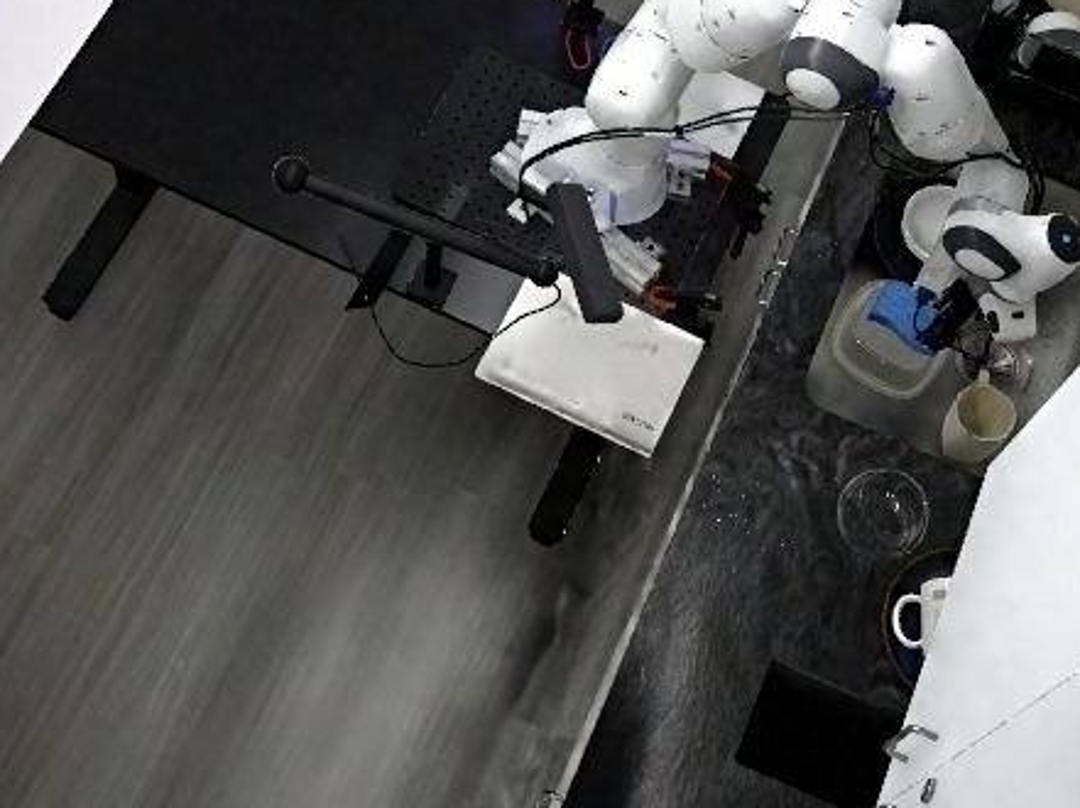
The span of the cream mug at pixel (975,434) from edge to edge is 12 cm.
